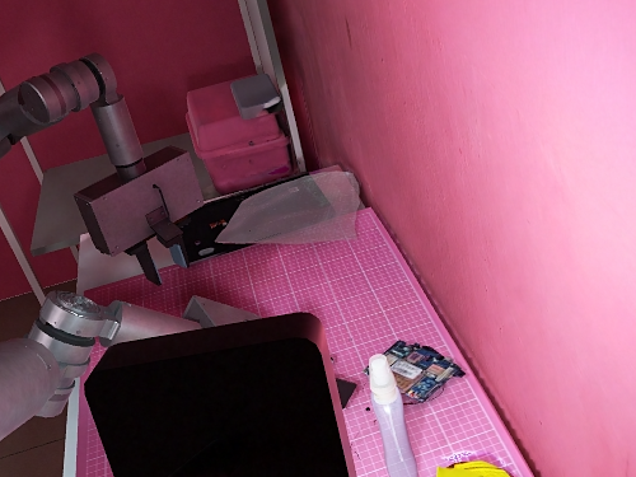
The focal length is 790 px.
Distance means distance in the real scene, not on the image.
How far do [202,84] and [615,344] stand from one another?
7.124 feet

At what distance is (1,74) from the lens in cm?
240.5

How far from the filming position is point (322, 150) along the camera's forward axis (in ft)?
5.518

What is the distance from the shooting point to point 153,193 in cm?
106.1

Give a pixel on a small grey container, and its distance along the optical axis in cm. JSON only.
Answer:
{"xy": [248, 93], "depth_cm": 170.8}

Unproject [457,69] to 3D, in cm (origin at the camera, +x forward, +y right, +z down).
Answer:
(67.7, 11.9, -14.5)

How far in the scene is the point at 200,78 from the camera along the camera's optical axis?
252.6 centimetres

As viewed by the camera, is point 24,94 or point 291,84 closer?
point 24,94

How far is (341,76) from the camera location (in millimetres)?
1223

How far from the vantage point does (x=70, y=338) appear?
0.663 metres

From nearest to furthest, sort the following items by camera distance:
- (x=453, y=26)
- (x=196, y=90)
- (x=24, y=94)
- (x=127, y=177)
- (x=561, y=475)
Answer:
(x=453, y=26), (x=561, y=475), (x=24, y=94), (x=127, y=177), (x=196, y=90)

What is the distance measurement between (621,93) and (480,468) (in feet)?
1.423

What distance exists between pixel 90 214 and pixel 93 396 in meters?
0.766

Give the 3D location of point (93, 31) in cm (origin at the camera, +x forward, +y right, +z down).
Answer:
(239.8, -65.1, -60.3)

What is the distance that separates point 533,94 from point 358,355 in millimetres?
481

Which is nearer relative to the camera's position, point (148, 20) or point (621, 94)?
point (621, 94)

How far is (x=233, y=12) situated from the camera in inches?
96.50

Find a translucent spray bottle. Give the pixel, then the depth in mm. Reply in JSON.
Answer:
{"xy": [403, 467], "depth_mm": 740}

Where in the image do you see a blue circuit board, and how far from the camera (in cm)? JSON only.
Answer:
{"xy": [403, 358], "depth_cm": 91.1}

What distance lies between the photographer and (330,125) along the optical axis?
1.477m

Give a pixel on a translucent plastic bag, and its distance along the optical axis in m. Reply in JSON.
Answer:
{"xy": [324, 207], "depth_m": 1.204}
